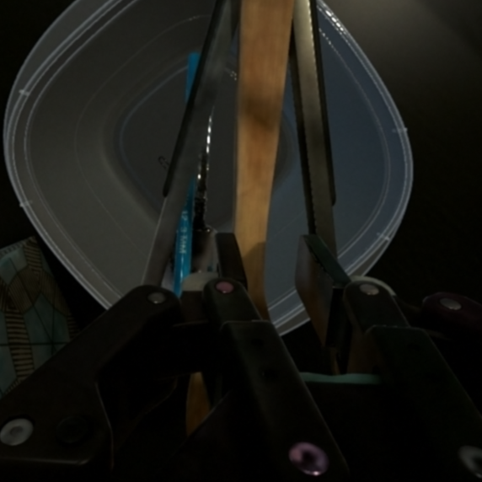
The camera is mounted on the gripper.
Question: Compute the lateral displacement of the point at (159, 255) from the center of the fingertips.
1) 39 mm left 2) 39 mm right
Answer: 1

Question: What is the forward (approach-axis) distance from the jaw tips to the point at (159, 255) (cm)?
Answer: 1.9 cm.

